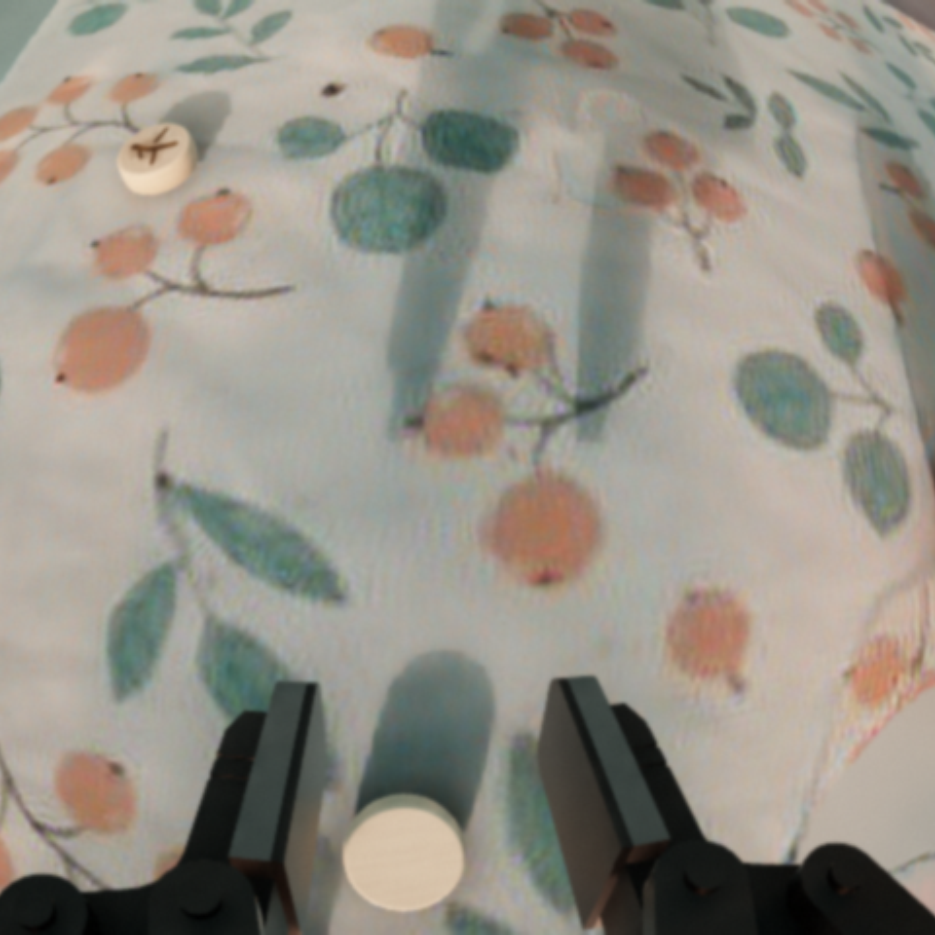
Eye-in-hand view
Lining up the fingers on the spot at pixel (246, 170) means moving them 5.2 cm to the left and 10.4 cm up.
The approach depth from the fingertips to the spot at pixel (509, 361) is about 7.5 cm.
Looking through the wrist camera, the vertical separation between the gripper's forward line and the spot at pixel (425, 470) is 2.7 cm up.
Horizontally, the spot at pixel (509, 361) is offset from the gripper to the right.
The vertical component of the spot at pixel (509, 361)'s offset from the gripper axis, in the wrist image, is 5.0 cm up.
In the pointing direction, the distance still to close between the jaws and the spot at pixel (246, 170) is 11.4 cm.
